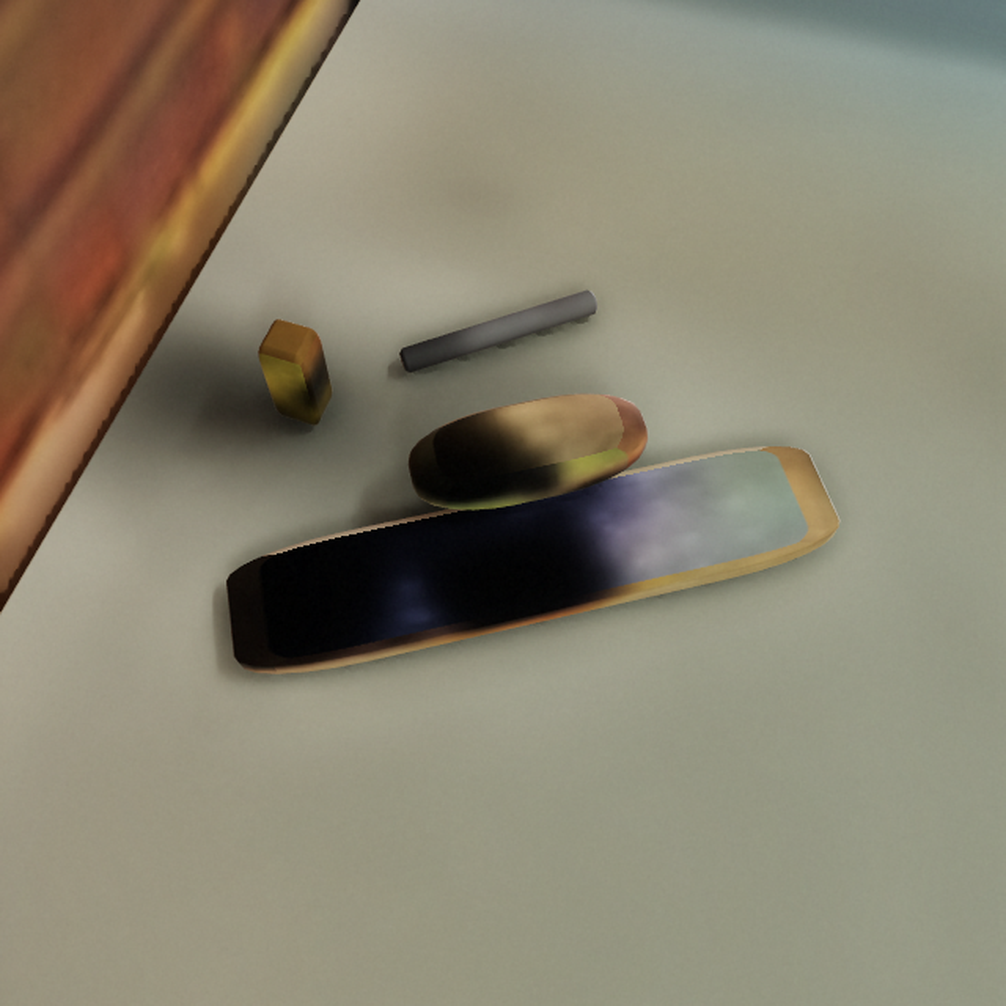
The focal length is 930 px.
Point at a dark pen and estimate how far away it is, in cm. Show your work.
Pixel: (544, 319)
Edges: (401, 362), (595, 300)
Size in the image = sqrt((595 - 401)^2 + (362 - 300)^2) = 204 px
Physical size: about 7.9 cm
Distance = focal length * physical size / size in the image = 930 * 7.9 / 204 = 36.0 cm
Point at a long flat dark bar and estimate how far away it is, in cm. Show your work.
Pixel: (579, 527)
Edges: (226, 581), (802, 449)
Size in the image = sqrt((802 - 226)^2 + (581 - 449)^2) = 591 px
Physical size: about 20.4 cm
Distance = focal length * physical size / size in the image = 930 * 20.4 / 591 = 32.1 cm
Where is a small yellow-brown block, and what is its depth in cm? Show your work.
Pixel: (299, 392)
Edges: (265, 379), (326, 365)
Size in the image = sqrt((326 - 265)^2 + (379 - 365)^2) = 63 px
Physical size: about 2.1 cm
Distance = focal length * physical size / size in the image = 930 * 2.1 / 63 = 31.0 cm
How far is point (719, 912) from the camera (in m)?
0.27
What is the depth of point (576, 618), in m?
0.31
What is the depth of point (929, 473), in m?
0.34
